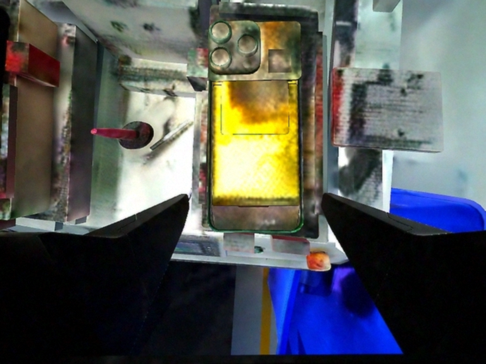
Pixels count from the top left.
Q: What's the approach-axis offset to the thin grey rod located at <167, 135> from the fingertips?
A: 114mm.
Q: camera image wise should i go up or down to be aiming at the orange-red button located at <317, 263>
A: Down.
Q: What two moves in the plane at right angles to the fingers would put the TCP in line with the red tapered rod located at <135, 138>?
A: Left 130mm, then up 25mm.
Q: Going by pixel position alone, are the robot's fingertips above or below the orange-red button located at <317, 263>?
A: Above.
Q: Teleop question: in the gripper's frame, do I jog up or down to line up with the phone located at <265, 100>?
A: Up.
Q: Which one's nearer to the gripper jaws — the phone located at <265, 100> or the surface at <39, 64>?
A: The phone located at <265, 100>.
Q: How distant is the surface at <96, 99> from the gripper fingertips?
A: 234mm.
